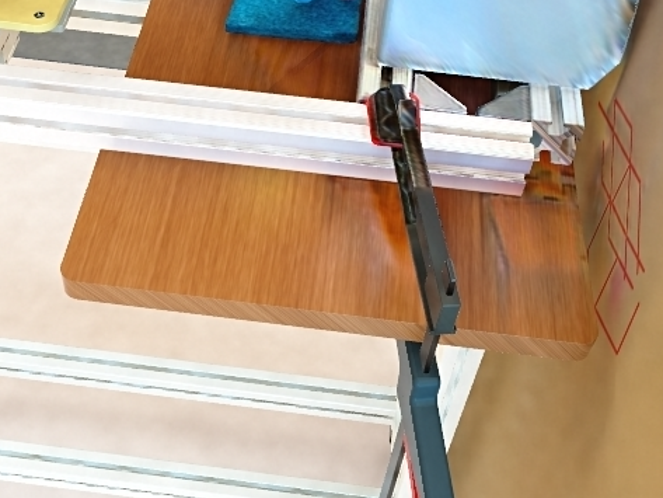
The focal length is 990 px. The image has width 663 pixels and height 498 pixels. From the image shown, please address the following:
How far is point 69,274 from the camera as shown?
2.033 feet

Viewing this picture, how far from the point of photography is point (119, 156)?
691 millimetres

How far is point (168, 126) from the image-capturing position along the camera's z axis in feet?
2.206

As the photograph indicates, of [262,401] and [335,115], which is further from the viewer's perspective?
[262,401]

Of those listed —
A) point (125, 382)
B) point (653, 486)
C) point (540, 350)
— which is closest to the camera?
point (653, 486)

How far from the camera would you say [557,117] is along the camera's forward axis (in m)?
0.720

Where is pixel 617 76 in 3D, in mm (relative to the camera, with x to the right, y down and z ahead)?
(205, -124, 717)

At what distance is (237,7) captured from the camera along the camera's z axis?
80.3 centimetres

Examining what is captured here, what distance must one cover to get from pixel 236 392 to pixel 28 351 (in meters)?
0.288

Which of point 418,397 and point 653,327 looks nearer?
point 653,327

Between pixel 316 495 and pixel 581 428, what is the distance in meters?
0.583

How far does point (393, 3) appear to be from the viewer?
679 millimetres

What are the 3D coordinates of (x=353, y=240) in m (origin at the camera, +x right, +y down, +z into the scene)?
(0.015, -0.006, 0.660)

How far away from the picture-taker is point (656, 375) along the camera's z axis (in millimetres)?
566

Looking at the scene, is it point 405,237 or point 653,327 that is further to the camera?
point 405,237

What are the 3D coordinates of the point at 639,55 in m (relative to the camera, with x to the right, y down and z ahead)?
(0.206, -0.129, 0.670)

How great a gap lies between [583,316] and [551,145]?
0.140 m

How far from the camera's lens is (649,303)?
592mm

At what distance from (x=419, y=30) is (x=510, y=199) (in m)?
0.135

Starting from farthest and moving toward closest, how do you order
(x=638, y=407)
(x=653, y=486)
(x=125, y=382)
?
(x=125, y=382) → (x=638, y=407) → (x=653, y=486)

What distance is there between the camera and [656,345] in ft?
1.876

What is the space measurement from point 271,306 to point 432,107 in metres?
0.191
